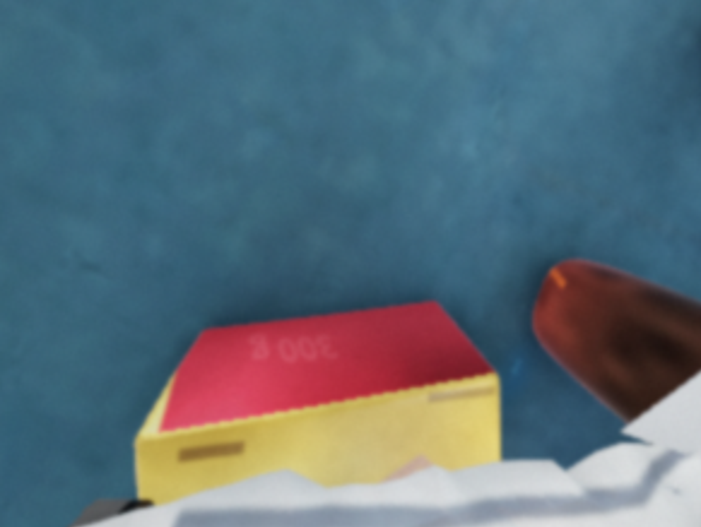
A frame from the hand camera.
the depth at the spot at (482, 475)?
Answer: approximately 7.0cm
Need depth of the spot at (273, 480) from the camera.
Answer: approximately 7.3cm
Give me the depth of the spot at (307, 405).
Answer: approximately 14.8cm
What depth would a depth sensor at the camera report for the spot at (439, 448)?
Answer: approximately 15.1cm
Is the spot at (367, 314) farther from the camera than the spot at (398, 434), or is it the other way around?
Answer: the spot at (367, 314)
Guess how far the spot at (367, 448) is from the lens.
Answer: approximately 15.0cm
